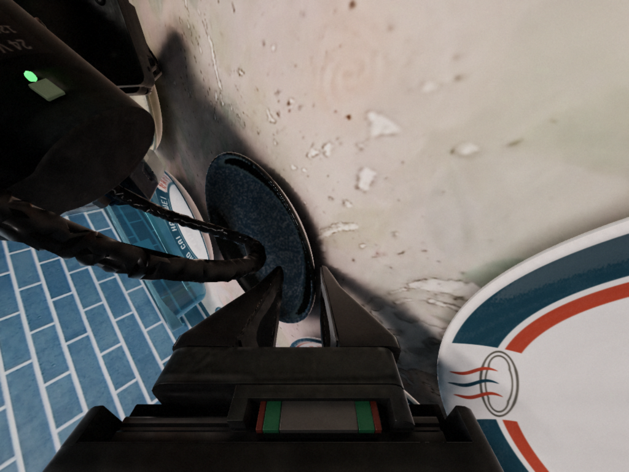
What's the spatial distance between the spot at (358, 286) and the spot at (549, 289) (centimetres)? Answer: around 8.7 centimetres
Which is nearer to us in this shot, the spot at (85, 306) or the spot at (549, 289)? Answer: the spot at (549, 289)
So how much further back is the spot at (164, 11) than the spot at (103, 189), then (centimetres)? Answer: around 6.8 centimetres
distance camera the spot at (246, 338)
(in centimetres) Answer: around 7.5 centimetres
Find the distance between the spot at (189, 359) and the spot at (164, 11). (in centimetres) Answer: around 26.3 centimetres
